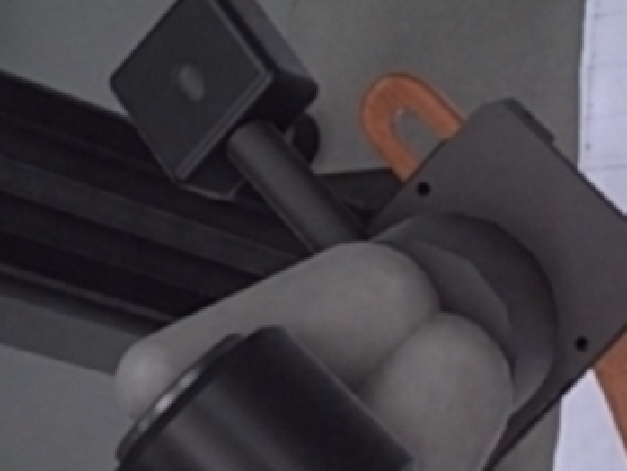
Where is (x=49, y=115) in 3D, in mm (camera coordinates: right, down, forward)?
(-119, -54, 1554)

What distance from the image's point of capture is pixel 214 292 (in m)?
1.660

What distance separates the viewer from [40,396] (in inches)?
90.71

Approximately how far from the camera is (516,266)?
85.8cm

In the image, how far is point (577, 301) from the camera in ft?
2.866

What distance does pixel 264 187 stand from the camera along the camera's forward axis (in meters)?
0.874

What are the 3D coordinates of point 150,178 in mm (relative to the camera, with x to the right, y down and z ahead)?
(-77, -27, 1628)

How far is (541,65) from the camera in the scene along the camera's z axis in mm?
1851

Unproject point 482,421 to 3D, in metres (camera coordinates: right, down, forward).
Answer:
(0.040, 0.044, 0.816)

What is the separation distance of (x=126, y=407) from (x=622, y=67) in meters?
0.479

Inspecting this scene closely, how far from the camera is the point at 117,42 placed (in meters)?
2.331

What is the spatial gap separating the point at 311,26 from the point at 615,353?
1006 millimetres

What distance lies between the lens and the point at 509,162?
873mm

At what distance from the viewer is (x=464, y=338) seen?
0.821 meters
